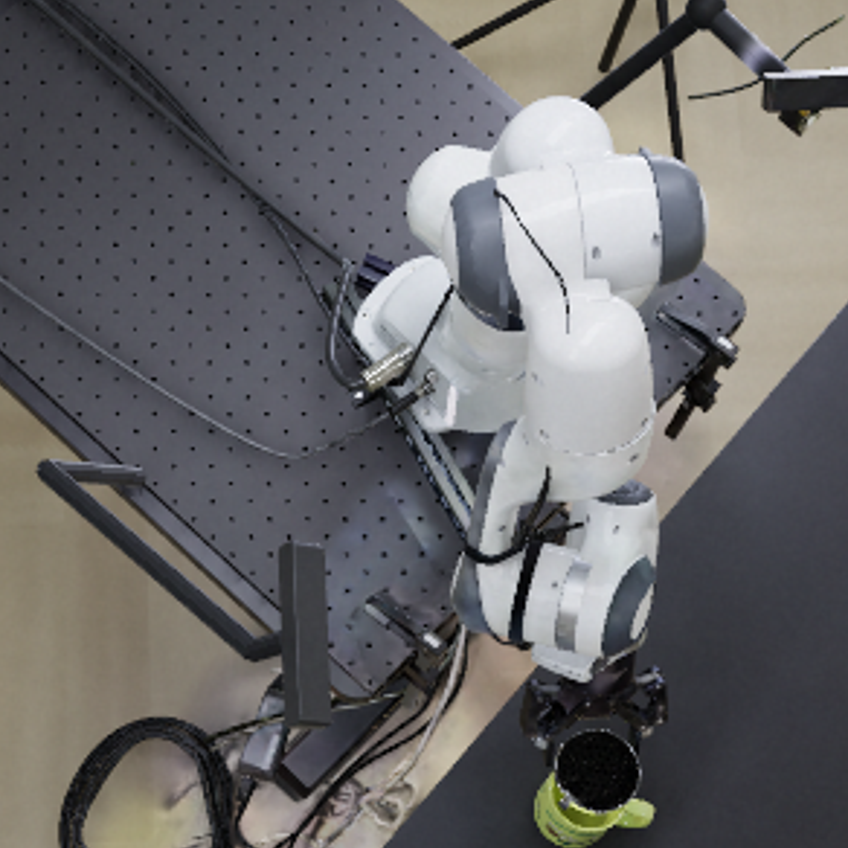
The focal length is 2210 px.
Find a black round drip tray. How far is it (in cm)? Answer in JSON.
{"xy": [605, 771], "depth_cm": 229.8}
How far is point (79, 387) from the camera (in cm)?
250.0
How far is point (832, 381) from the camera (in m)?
2.59
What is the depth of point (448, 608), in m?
2.45
